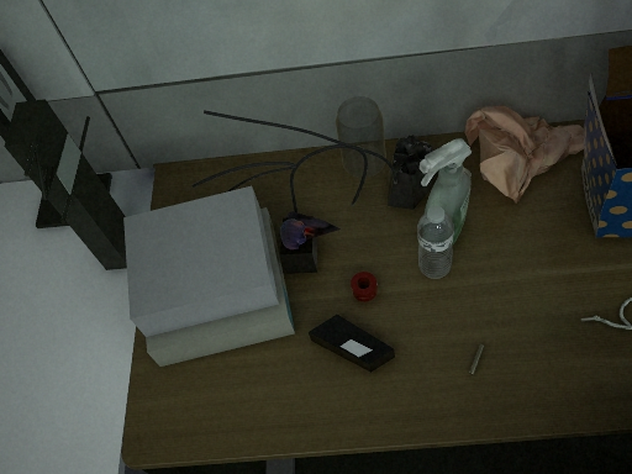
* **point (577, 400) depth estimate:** 1.15 m
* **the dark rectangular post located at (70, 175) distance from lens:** 1.17 m
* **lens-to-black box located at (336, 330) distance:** 1.23 m
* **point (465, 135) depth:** 1.41 m
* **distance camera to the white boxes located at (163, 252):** 1.24 m
